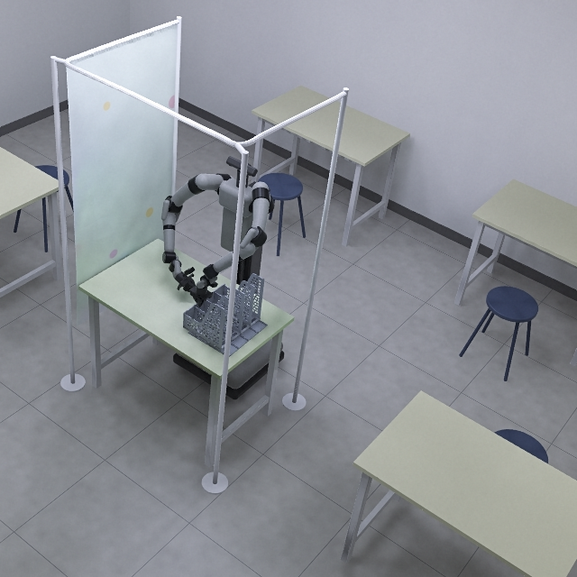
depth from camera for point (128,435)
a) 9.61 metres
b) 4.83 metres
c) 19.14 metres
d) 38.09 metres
b
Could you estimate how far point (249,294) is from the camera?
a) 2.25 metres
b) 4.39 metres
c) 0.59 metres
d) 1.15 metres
b
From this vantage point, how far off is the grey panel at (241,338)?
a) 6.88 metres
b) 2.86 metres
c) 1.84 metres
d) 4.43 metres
d
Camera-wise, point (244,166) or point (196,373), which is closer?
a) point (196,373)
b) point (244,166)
b
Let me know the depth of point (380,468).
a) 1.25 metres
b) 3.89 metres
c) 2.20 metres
b
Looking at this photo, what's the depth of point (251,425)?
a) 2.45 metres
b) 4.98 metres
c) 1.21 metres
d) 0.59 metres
b
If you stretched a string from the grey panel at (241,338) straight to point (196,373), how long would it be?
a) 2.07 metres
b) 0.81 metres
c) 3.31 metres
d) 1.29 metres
b
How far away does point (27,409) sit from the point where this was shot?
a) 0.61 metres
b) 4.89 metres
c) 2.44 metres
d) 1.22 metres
b
